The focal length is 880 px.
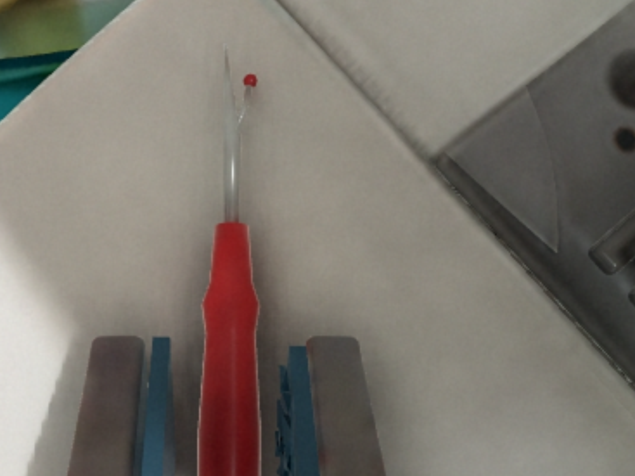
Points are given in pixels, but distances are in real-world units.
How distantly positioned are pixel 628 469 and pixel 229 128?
7.1cm

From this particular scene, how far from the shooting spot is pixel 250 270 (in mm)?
120

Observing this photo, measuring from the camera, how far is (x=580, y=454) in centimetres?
12.1

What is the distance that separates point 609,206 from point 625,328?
1.7cm

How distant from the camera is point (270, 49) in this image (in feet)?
0.433

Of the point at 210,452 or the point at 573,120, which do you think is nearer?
the point at 210,452

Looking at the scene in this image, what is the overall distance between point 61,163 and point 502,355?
2.67 inches

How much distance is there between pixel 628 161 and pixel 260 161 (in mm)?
52

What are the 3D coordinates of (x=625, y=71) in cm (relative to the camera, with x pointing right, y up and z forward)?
(4.4, 2.4, 13.5)

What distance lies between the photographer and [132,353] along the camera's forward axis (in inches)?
3.82

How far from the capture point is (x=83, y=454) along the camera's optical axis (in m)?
0.085

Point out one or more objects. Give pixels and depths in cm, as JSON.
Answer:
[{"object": "red seam ripper", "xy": [218, 435], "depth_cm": 11.1}]

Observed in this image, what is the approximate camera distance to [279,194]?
12.7 centimetres

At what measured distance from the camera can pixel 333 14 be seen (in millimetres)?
132

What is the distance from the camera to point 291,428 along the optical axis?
9.3cm

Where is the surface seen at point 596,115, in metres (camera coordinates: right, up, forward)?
(0.039, 0.017, 0.133)
